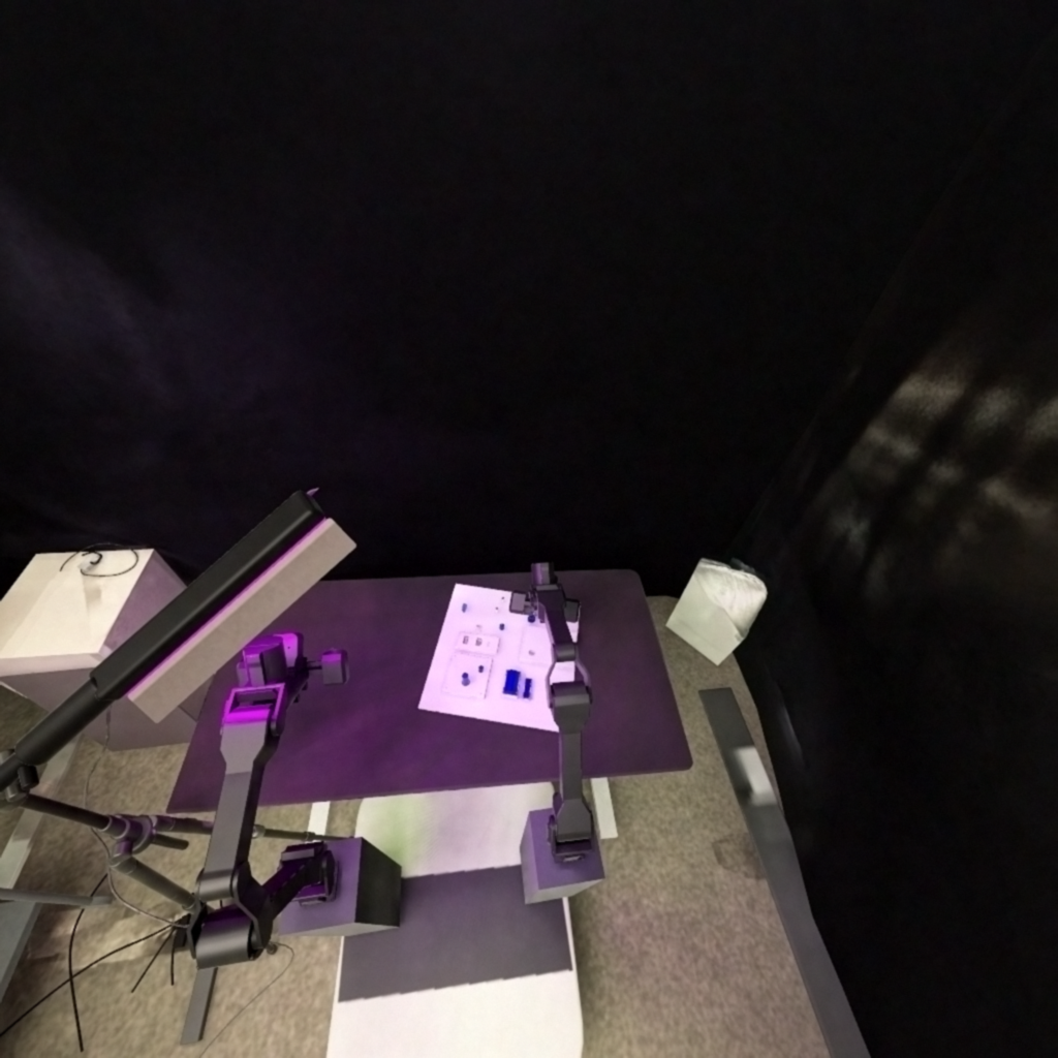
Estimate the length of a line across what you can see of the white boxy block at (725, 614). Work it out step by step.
Real span ≈ 31.8 cm
Edges: (683, 592), (749, 627)
Apparent span = √((749 − 683)² + (627 − 592)²) = 75 px
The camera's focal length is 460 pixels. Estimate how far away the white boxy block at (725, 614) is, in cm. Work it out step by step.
Depth = focal length × real span ÷ apparent span = 460 × 31.8 ÷ 75 = 195.0 cm
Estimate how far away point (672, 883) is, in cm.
163.5
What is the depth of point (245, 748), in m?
0.648
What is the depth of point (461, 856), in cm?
141.7
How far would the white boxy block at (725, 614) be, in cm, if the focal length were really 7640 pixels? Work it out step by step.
Depth = focal length × real span ÷ apparent span = 7640 × 31.8 ÷ 75 = 3239.4 cm
